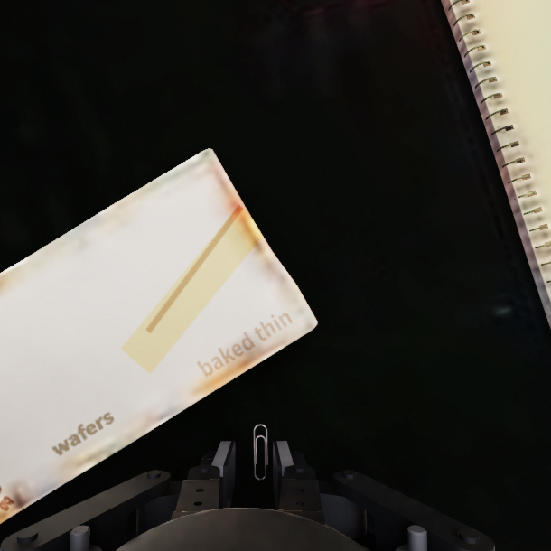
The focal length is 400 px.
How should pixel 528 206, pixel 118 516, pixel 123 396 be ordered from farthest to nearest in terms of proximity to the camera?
pixel 528 206
pixel 123 396
pixel 118 516

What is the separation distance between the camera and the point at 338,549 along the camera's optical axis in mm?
62

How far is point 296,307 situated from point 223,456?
7.3 cm

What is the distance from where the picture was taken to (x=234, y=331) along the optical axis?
161mm

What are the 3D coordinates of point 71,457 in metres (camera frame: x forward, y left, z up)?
(0.153, 0.081, -0.073)

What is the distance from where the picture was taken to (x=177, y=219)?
16.5 cm

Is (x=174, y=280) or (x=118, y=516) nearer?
(x=118, y=516)

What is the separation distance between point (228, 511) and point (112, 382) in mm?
107

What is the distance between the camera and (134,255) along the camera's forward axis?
0.533 ft

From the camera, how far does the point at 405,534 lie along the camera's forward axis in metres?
0.116

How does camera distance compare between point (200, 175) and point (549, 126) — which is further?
point (549, 126)

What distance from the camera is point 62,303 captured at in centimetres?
15.9

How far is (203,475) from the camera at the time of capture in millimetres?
145

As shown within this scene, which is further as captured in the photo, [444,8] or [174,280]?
[444,8]

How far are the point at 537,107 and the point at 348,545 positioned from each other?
0.788ft

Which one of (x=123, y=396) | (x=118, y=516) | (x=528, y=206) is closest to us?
(x=118, y=516)

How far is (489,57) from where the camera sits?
0.726ft

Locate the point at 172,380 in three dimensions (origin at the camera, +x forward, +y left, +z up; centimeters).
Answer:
(15.8, 4.2, -4.2)

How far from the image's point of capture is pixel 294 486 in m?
0.125

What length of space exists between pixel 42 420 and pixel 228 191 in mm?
120

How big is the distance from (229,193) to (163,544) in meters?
0.131

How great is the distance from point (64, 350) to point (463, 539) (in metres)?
0.150

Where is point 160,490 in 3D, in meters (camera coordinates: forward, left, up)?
(0.138, 0.041, -0.077)
